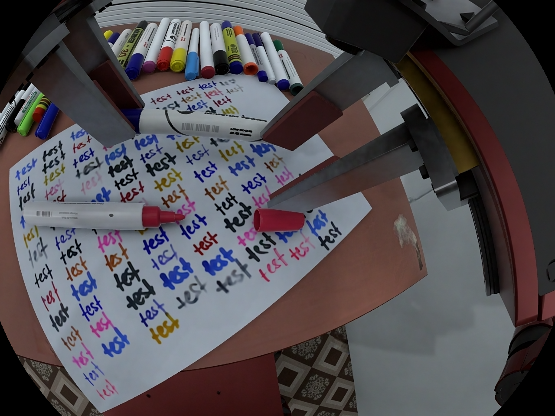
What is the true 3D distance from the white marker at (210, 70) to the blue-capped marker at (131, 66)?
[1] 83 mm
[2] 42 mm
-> 1
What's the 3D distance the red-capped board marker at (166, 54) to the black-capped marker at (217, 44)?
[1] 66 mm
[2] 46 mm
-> 1
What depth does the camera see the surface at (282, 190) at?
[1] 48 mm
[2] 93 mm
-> 2
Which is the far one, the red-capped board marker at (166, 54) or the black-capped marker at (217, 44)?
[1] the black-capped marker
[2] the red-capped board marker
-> 1
